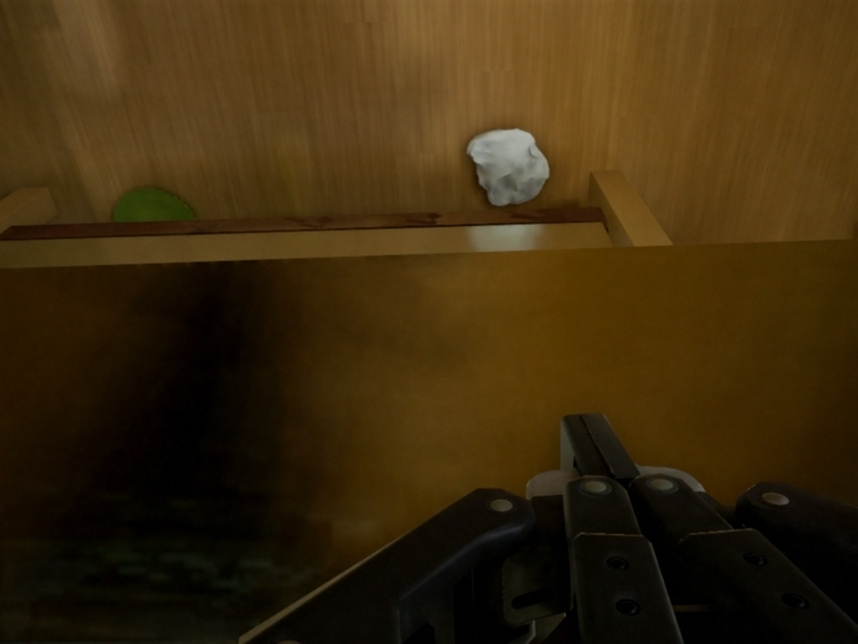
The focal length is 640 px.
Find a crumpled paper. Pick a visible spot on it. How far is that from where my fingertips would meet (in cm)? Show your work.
Where the fingertips would meet: at (580, 449), depth ≈ 16.7 cm
Crumpled paper: at (509, 154), depth ≈ 89.3 cm
Forward = object depth - fingertip depth = 89.3 - 16.7 = 72.6 cm
Right of the fingertips ≈ 7.2 cm
Down from the fingertips ≈ -26.5 cm
Total distance = sqrt(forward^2 + right^2 + down^2) = sqrt(72.6^2 + 7.2^2 + (-26.5)^2) = 77.6 cm
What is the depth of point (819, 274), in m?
0.25
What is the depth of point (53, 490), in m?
0.18
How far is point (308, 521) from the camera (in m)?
0.16
